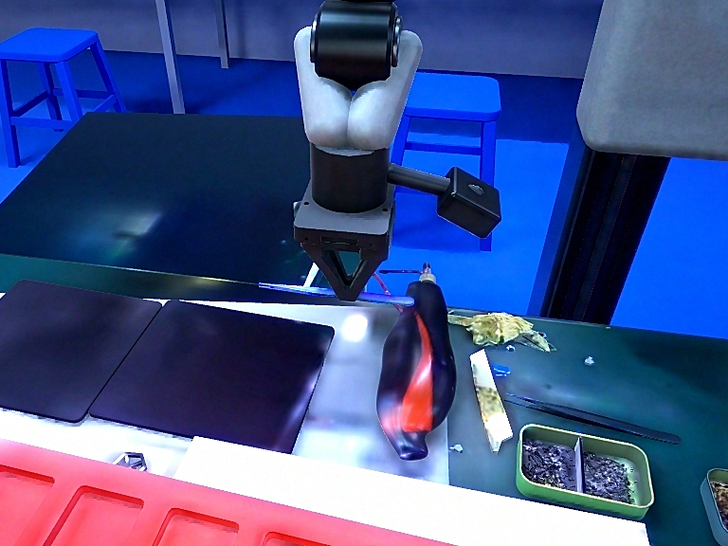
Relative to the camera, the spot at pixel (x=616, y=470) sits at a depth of 48.0 centimetres.
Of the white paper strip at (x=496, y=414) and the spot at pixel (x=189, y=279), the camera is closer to the white paper strip at (x=496, y=414).
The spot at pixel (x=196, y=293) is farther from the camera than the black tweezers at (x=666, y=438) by 12.8 centimetres.
